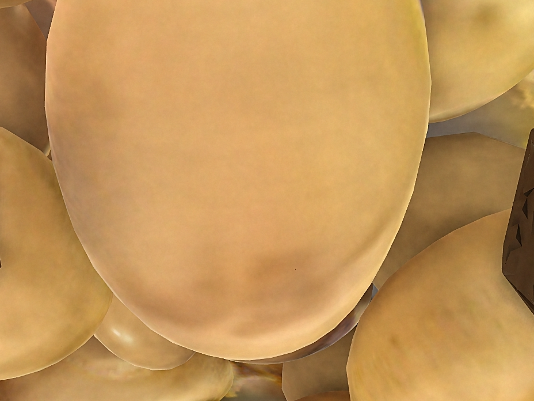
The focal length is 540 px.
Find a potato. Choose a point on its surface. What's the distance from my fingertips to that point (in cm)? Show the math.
Where the fingertips would meet: at (249, 200), depth ≈ 8.7 cm
Potato: at (285, 114), depth ≈ 7.1 cm
Ahead = object depth - fingertip depth = 7.1 - 8.7 = -1.6 cm
Right of the fingertips ≈ 0.5 cm
Down from the fingertips ≈ -1.2 cm
Distance = √(ahead² + right² + down²) = √((-1.6)² + 0.5² + (-1.2)²) = 2.1 cm
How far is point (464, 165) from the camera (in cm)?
15.7
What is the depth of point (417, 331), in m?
0.107
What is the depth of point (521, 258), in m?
0.083
